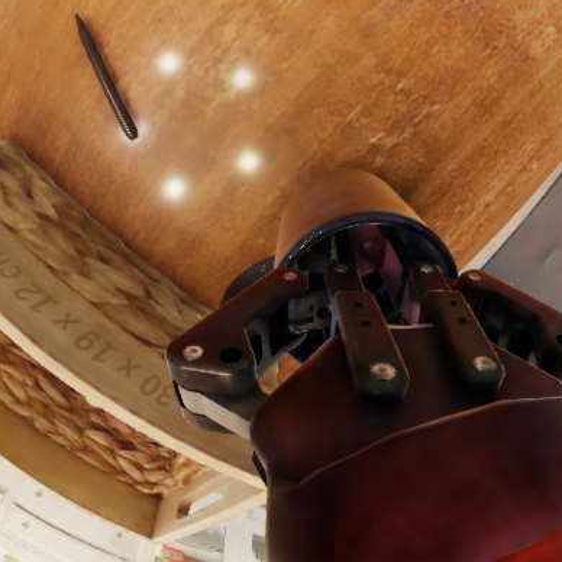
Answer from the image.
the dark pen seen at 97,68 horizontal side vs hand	left
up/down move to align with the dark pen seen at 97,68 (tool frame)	up 10.5 cm
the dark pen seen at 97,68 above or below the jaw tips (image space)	above
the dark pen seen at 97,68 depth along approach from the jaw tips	4.8 cm
